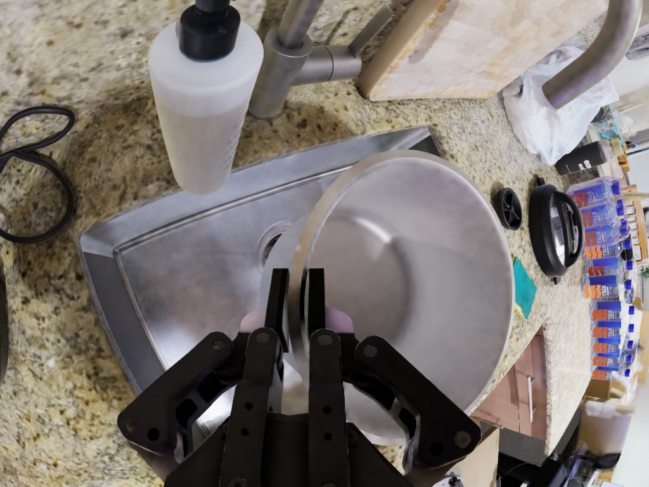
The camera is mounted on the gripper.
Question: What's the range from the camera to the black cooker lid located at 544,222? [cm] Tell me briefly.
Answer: 47.4 centimetres or so.

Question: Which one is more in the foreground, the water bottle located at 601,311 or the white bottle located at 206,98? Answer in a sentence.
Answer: I'd say the white bottle.

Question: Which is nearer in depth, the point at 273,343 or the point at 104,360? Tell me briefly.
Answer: The point at 273,343, by the look of it.

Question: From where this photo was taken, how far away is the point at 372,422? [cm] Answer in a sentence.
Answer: That's 15.2 centimetres.

